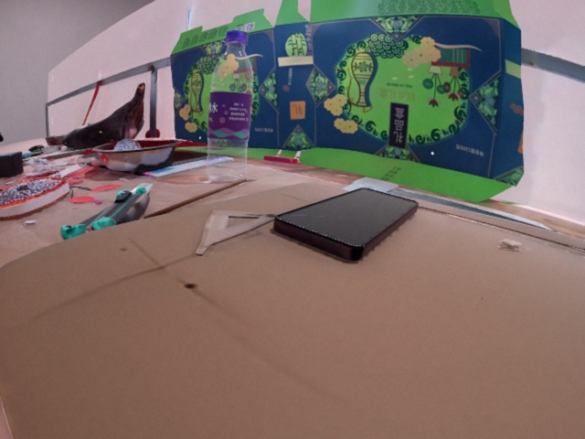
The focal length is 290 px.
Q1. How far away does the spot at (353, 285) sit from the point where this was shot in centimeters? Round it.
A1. 16

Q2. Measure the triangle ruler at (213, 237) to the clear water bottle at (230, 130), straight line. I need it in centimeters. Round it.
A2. 23

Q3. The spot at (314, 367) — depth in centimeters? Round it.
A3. 11

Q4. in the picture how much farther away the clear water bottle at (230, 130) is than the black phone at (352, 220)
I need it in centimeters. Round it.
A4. 15

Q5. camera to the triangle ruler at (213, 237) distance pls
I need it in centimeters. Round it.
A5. 20

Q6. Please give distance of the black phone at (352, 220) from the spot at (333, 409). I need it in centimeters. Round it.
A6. 16

